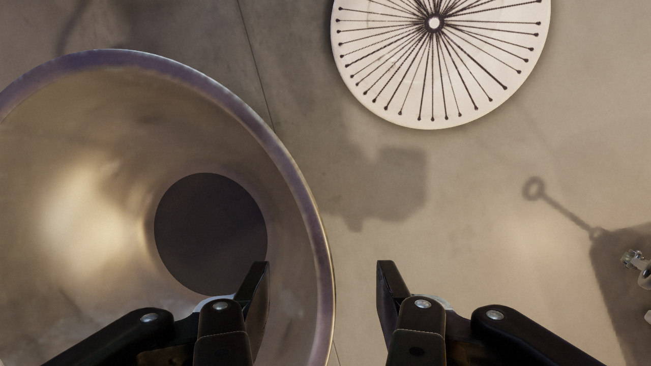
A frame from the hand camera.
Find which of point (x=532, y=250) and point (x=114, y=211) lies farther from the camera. Point (x=114, y=211).
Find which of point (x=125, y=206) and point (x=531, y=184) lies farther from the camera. Point (x=125, y=206).
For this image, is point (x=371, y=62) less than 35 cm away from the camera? Yes.
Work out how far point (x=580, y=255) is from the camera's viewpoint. 18.7 cm.
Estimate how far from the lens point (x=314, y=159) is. 21.3 cm.
